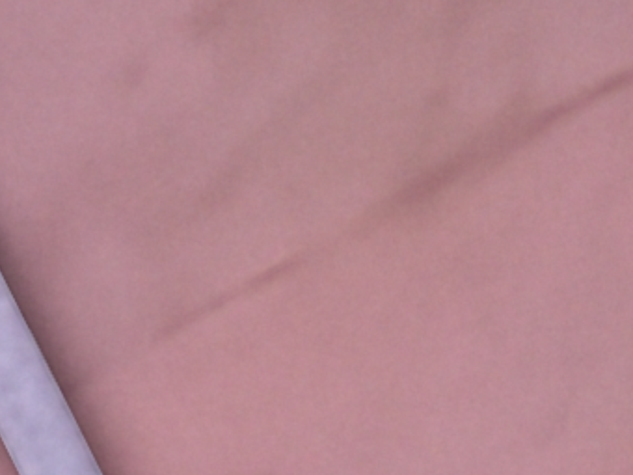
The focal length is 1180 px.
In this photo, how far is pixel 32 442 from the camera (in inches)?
4.88

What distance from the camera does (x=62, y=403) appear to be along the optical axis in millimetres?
127

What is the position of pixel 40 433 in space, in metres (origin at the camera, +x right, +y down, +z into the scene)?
(-0.029, 0.020, 0.124)

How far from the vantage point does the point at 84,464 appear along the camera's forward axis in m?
0.13

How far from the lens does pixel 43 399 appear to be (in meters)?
0.12

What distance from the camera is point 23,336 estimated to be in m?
0.13

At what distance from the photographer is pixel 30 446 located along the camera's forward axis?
12.4 centimetres

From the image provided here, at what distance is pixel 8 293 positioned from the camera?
0.13 metres

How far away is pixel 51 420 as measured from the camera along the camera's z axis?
12.5cm

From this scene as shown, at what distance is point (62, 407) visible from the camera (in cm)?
12.7
